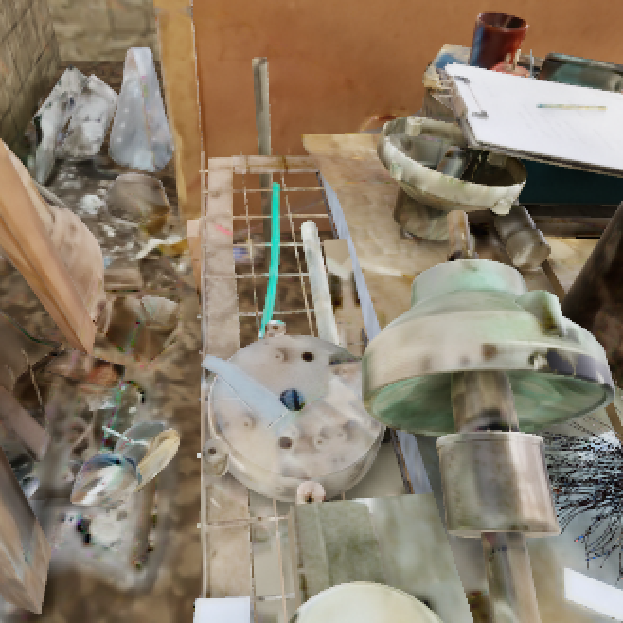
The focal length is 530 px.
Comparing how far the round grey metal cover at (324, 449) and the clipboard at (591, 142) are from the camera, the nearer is the round grey metal cover.
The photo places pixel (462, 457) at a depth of 31.2 cm.
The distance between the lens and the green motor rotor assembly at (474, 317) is 30.5 cm.
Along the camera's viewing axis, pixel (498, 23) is 88.7 cm out.
